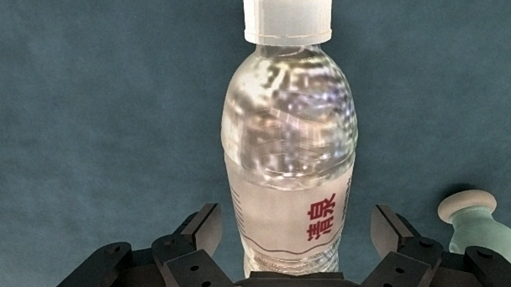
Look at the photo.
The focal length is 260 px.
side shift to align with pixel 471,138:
right: 10.4 centimeters
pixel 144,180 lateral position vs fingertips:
left: 10.3 centimeters
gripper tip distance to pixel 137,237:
14.3 centimeters
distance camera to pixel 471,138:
15.5 centimeters
